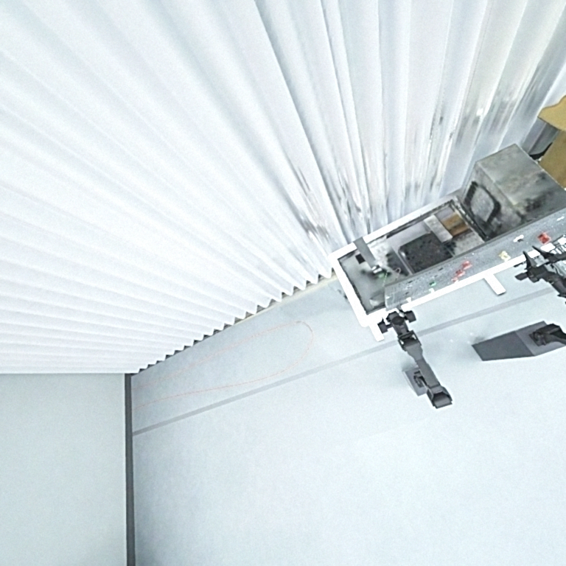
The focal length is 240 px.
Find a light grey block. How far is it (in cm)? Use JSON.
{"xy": [434, 222], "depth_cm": 155.8}
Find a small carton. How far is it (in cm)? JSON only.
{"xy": [450, 225], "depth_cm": 151.6}
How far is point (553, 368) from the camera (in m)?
1.752
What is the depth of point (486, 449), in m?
1.764
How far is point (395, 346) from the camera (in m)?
2.218
